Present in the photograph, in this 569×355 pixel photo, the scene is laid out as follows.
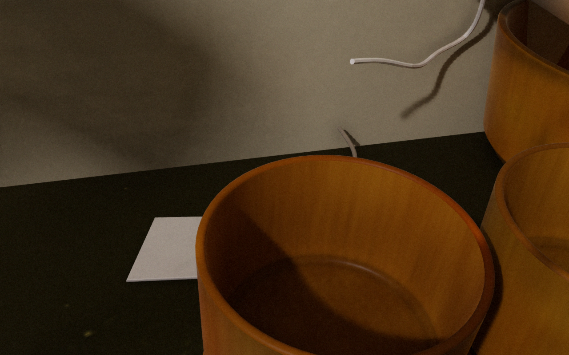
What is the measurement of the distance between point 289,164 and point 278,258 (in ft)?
0.140

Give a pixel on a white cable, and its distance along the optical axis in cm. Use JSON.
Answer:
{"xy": [446, 46], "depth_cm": 41.7}

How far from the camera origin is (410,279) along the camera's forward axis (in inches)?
8.21

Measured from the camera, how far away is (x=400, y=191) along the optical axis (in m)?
0.197

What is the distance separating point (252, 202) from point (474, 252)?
0.073m

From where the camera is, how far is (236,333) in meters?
0.143

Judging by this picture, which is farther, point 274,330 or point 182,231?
point 182,231

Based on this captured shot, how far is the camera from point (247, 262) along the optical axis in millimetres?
208

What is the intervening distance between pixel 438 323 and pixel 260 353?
0.081 metres

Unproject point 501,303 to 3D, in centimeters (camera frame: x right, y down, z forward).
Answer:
(7.1, 4.1, 18.5)

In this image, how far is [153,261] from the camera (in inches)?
12.44

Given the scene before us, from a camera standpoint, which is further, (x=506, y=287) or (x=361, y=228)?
(x=361, y=228)

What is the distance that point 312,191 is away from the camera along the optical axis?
205mm

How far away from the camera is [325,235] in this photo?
218mm

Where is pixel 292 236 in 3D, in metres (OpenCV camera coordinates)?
(0.003, 0.022, 0.215)

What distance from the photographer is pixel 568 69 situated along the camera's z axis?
1.590ft

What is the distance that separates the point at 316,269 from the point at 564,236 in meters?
0.107

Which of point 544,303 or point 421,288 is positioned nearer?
point 544,303
